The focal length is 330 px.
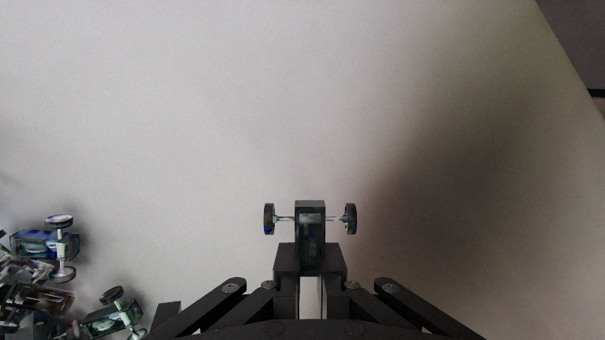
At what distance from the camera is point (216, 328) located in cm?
7.3

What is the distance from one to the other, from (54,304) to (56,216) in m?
0.044

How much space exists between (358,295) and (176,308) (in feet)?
0.153

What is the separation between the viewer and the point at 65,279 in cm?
14.6

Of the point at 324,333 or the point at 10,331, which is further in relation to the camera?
the point at 10,331

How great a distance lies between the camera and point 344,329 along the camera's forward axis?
0.215ft

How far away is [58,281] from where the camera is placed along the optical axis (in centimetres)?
14.4

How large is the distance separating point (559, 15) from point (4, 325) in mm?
608

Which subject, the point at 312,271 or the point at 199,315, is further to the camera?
the point at 312,271

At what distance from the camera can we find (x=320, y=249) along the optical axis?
11.0 centimetres

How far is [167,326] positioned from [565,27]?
22.51 inches

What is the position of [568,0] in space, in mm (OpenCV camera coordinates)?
(326, -208, 406)

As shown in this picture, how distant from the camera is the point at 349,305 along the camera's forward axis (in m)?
0.084

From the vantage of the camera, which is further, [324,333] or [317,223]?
[317,223]

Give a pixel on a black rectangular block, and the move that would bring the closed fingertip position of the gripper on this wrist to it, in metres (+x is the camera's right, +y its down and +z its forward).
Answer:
(311, 236), offset (0.001, -0.012, -0.010)

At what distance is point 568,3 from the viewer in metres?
0.410

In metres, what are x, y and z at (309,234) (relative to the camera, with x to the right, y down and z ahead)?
(0.002, 0.021, 0.110)

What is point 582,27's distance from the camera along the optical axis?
0.418 m
